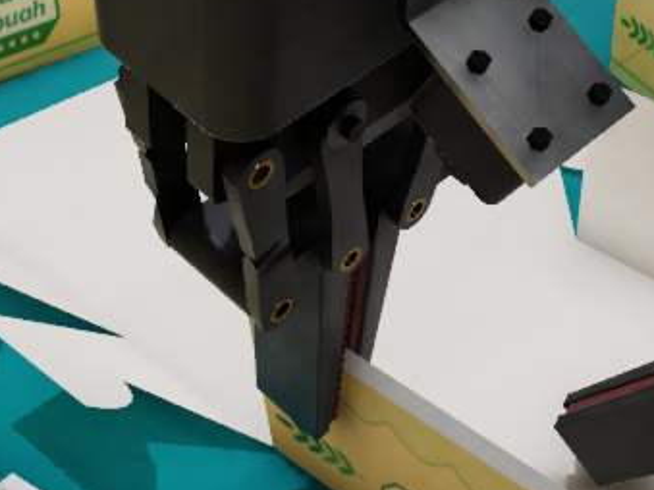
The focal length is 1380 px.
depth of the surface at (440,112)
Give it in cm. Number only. 23.2
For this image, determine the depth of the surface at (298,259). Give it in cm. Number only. 27.6
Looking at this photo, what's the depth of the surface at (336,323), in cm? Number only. 31.1
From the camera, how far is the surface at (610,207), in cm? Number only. 45.2
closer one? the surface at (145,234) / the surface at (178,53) surface at (178,53)
